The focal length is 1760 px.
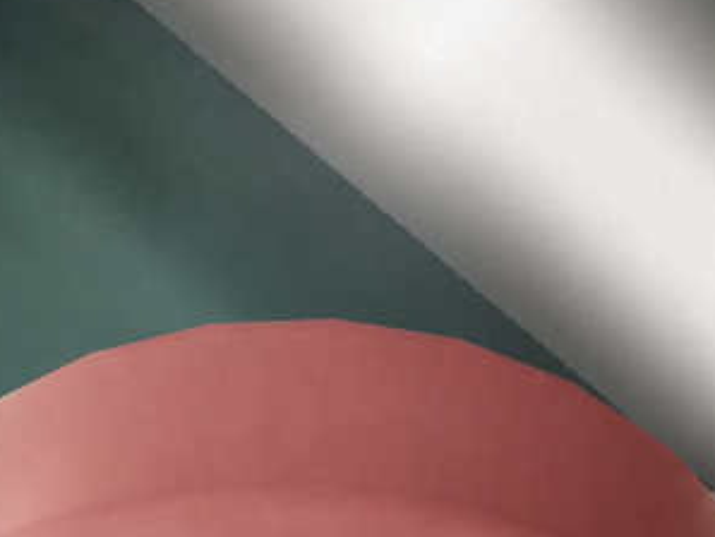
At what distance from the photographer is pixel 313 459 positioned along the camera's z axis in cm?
10.5

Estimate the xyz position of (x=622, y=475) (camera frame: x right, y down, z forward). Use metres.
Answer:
(0.018, 0.014, 0.116)

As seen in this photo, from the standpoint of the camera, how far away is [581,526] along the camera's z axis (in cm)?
10.6

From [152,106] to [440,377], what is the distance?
0.446 feet

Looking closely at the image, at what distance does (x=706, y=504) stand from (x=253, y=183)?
13.5cm

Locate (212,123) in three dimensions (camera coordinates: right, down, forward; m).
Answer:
(-0.020, -0.020, 0.246)

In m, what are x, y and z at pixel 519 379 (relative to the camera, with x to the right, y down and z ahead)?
(0.011, 0.008, 0.121)

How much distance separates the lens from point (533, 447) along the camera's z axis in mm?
113

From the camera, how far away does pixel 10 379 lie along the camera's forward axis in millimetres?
263

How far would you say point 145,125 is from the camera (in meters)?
0.246

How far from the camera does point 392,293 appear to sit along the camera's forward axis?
0.843ft

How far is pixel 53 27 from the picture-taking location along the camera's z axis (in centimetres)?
24.1

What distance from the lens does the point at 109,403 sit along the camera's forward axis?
116mm

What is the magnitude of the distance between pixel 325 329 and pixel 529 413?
1.5 cm

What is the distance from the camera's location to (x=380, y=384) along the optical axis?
0.115m
